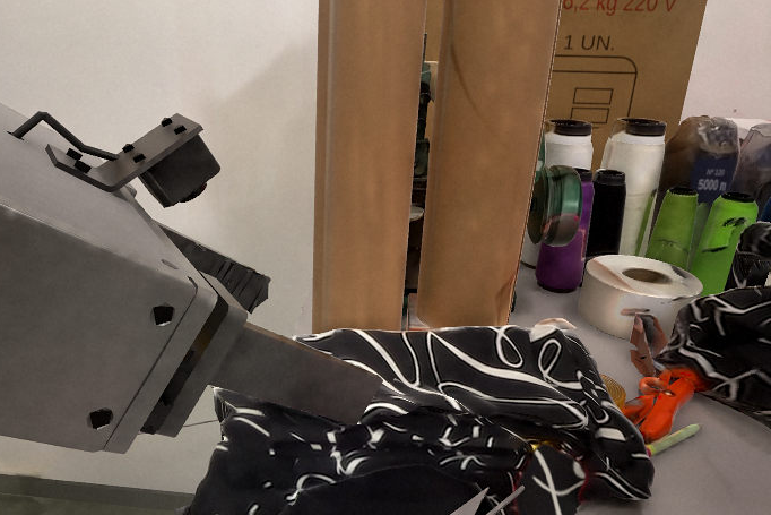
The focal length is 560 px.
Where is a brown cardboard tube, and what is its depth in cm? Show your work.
Pixel: (471, 264)
Opposite edges: (430, 144), (539, 154)
Size in the image = √((539 − 430)² + (154 − 144)²) = 109 px
Actual size ≈ 7.5 cm
Distance = focal length × actual size ÷ size in the image = 560 × 7.5 ÷ 109 = 38.5 cm
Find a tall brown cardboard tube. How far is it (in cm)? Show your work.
Pixel: (352, 96)
Opposite edges: (315, 151), (414, 153)
Size in the image = √((414 − 315)² + (153 − 151)²) = 99 px
Actual size ≈ 6.8 cm
Distance = focal length × actual size ÷ size in the image = 560 × 6.8 ÷ 99 = 38.5 cm
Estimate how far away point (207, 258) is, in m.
0.27
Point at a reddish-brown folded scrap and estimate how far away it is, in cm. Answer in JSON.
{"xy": [641, 332], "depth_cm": 49.0}
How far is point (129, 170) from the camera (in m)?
0.18
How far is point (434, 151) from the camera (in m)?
0.40
